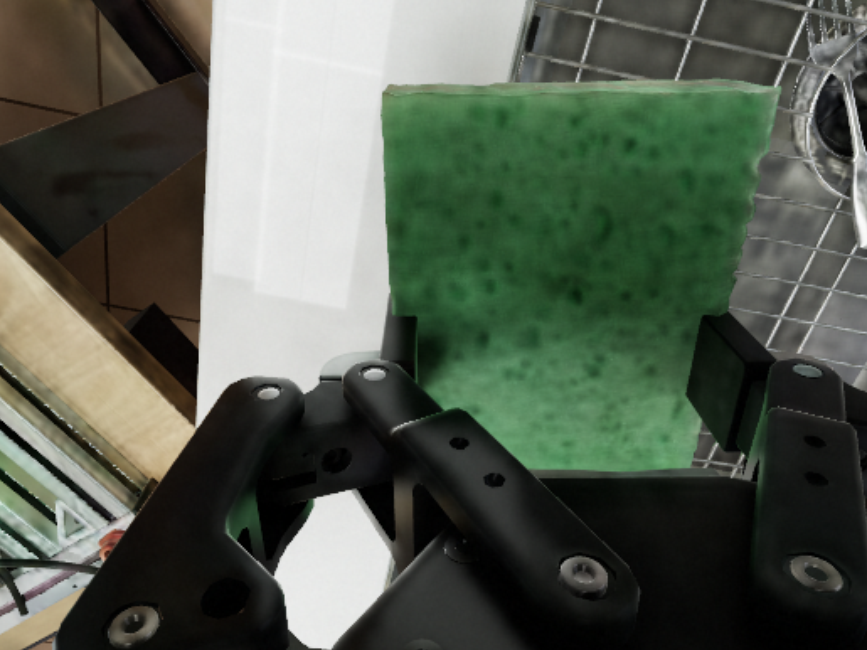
The left/right displacement of the metal utensil at x=862, y=197 relative to the tool tip is 25.8 cm right.
The fingertips would come level with the metal utensil at x=862, y=197 after a forward move of 27.0 cm.
